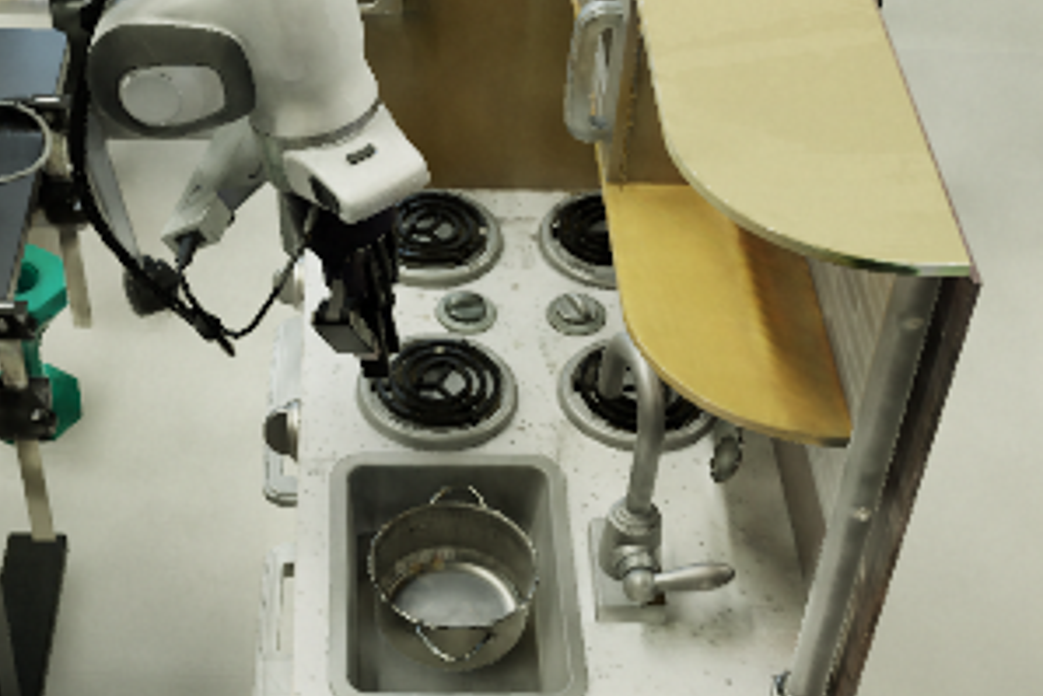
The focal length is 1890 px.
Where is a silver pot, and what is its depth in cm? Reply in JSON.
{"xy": [435, 613], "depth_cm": 148.2}
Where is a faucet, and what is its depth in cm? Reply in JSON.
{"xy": [656, 410], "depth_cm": 130.9}
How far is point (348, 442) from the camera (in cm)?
152.9
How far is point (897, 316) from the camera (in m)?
1.094
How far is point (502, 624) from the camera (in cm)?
141.0
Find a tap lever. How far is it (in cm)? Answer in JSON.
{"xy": [649, 585], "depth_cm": 135.3}
